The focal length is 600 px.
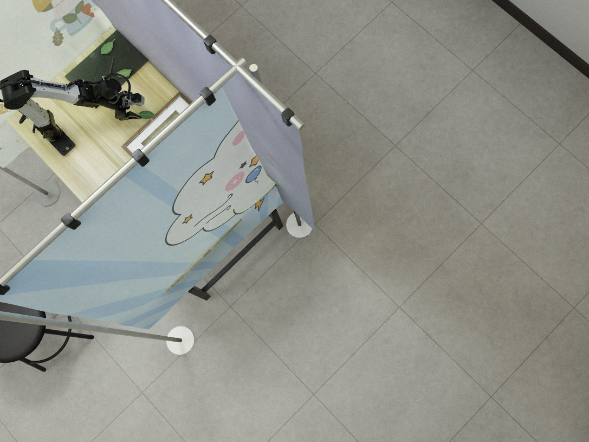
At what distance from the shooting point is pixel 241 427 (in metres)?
2.912

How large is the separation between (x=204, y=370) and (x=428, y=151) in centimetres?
160.6

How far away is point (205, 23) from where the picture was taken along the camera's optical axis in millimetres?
3429

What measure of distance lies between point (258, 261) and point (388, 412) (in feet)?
3.198

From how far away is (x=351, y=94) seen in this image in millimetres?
3265

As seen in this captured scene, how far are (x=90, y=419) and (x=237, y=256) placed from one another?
1.079 m

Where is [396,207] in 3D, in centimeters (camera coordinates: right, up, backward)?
(52.6, 6.7, -310.3)

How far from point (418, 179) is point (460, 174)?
220 millimetres

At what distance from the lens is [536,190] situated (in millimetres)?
3070

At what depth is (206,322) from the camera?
304.1 centimetres

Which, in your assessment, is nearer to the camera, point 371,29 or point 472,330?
point 472,330

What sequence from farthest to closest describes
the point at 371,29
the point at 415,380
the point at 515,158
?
the point at 371,29
the point at 515,158
the point at 415,380

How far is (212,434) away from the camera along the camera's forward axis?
291.5 centimetres

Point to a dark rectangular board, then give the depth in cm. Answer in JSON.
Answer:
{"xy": [86, 71], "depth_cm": 257.5}

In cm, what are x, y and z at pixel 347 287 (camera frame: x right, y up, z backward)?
(26.5, -33.3, -302.9)

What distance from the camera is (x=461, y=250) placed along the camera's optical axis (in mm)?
3028

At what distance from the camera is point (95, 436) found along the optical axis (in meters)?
2.954
